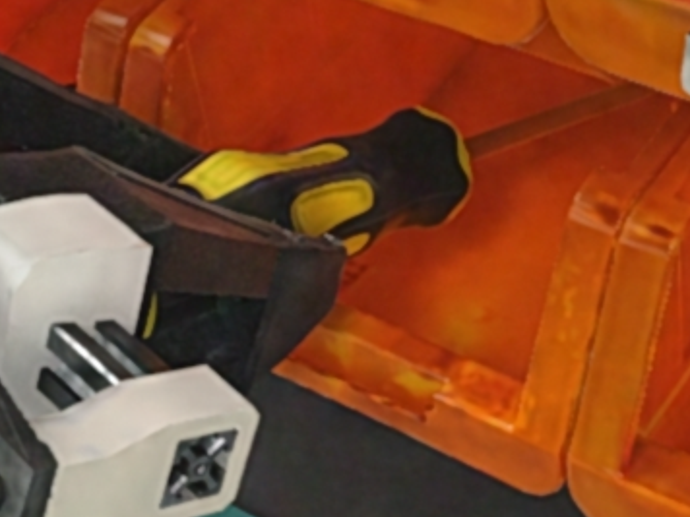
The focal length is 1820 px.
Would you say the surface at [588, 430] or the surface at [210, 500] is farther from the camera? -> the surface at [588, 430]
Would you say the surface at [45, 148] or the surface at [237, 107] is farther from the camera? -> the surface at [237, 107]
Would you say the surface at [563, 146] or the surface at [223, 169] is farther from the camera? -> the surface at [563, 146]
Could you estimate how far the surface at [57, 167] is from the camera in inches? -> about 9.9 inches
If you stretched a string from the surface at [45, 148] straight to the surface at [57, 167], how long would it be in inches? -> about 2.3 inches
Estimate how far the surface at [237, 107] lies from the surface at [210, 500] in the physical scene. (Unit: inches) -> about 5.8 inches
